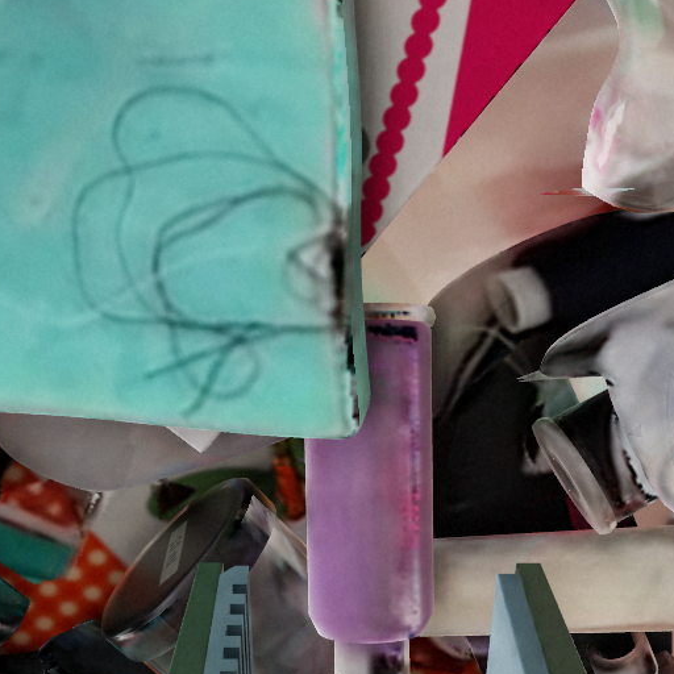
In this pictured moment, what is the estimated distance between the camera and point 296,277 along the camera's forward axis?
134 mm

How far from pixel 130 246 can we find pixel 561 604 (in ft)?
0.354

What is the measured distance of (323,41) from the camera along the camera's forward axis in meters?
0.127

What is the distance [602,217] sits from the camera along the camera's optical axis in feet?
0.563

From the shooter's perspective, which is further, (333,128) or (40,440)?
(40,440)

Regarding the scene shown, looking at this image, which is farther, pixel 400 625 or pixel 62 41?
pixel 400 625

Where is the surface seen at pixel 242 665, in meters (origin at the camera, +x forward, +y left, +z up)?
(0.119, 0.013, -0.044)

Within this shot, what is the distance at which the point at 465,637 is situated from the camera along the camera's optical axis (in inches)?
8.45

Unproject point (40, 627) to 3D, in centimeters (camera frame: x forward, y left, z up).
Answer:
(21.6, 7.3, -7.2)

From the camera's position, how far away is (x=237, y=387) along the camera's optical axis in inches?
5.48

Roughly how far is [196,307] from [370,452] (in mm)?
44

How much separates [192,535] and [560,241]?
0.095m

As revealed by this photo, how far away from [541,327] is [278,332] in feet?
0.216

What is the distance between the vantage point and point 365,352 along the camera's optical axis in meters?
0.152

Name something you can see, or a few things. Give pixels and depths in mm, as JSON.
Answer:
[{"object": "turquoise block", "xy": [162, 299], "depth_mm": 138}, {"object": "purple cylinder", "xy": [358, 578], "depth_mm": 157}]

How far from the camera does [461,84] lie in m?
0.146

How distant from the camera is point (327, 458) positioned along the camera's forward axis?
0.532 feet

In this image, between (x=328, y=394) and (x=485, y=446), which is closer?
(x=328, y=394)
